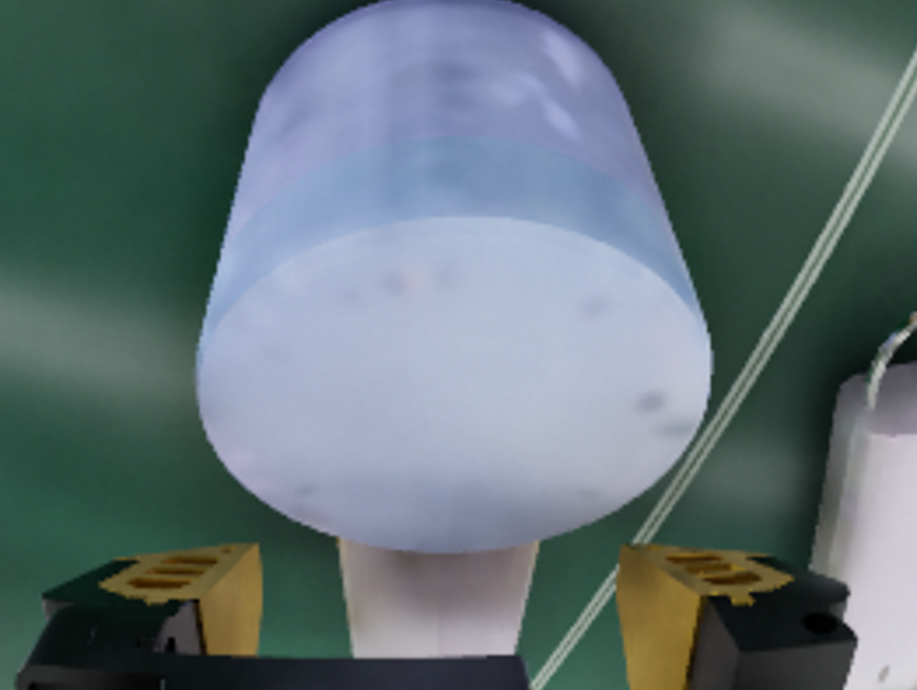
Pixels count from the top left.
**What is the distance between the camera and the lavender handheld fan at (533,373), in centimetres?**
10.1cm

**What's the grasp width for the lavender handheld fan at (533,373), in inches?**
2.3in

